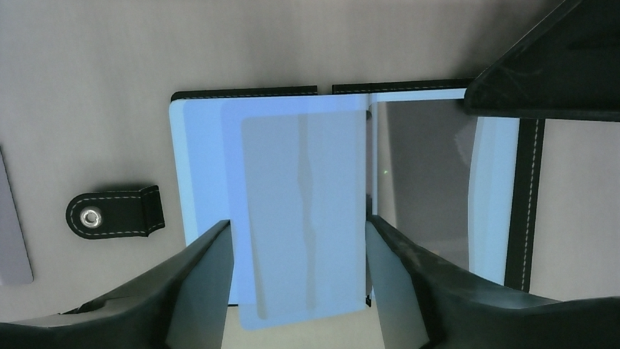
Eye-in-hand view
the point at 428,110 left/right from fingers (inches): right by 2.2
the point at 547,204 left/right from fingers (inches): right by 4.6
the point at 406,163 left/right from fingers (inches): right by 1.9
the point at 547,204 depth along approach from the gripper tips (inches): 0.4
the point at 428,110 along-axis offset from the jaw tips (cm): 3.2
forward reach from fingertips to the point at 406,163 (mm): 19
